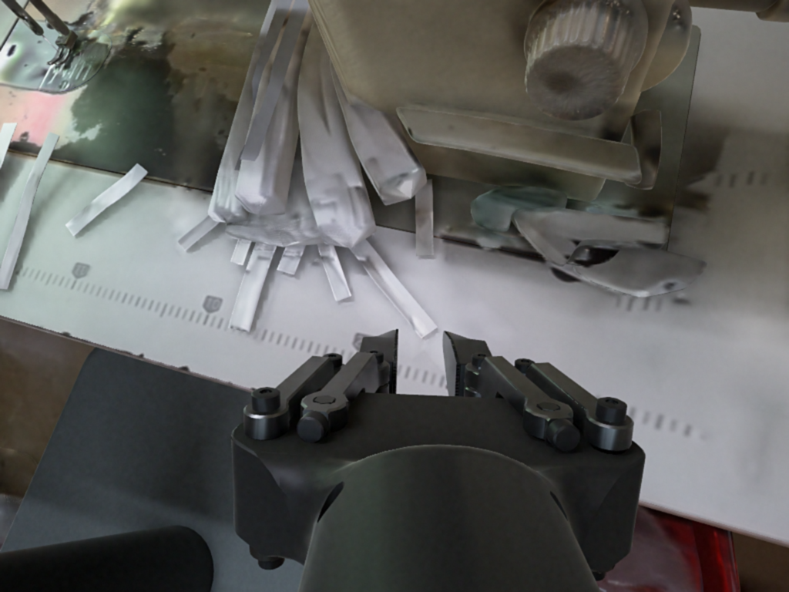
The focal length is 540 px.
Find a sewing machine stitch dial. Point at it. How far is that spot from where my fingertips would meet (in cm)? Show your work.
Where the fingertips would meet: at (420, 336), depth ≈ 23.7 cm
Sewing machine stitch dial: at (611, 42), depth ≈ 18.4 cm
Ahead = object depth - fingertip depth = 18.4 - 23.7 = -5.3 cm
Right of the fingertips ≈ 6.3 cm
Down from the fingertips ≈ -10.5 cm
Total distance = sqrt(ahead^2 + right^2 + down^2) = sqrt((-5.3)^2 + 6.3^2 + (-10.5)^2) = 13.3 cm
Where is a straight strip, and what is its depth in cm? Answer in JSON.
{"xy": [256, 263], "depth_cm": 33.5}
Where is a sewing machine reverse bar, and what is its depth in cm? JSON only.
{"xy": [517, 138], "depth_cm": 24.9}
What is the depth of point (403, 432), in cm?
12.4
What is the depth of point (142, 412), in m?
0.837
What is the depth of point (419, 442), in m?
0.120
